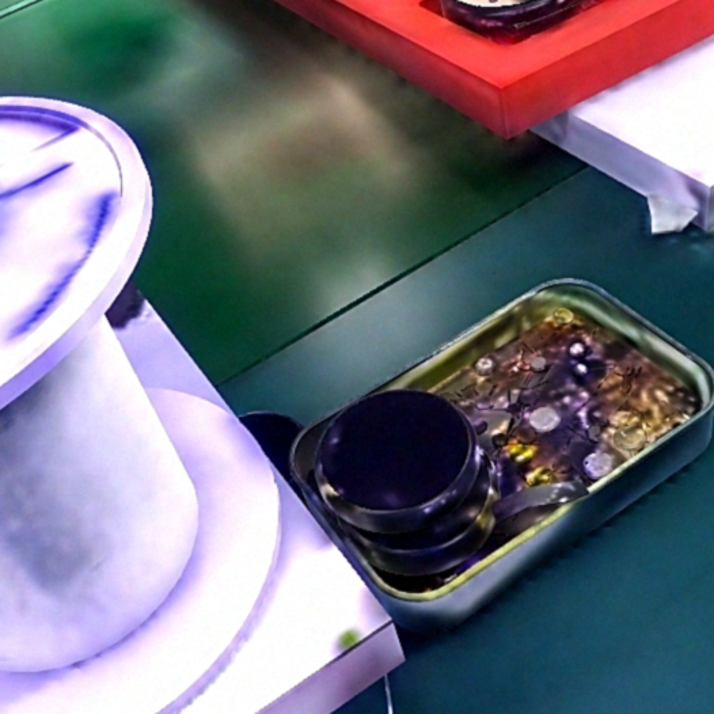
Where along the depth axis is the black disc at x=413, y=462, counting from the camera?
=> It's about 0.206 m away.
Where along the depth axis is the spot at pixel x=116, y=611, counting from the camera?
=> It's about 0.124 m away.
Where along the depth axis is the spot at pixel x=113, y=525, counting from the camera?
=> It's about 0.117 m away.
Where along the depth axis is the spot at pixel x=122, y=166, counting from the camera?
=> It's about 0.103 m away.
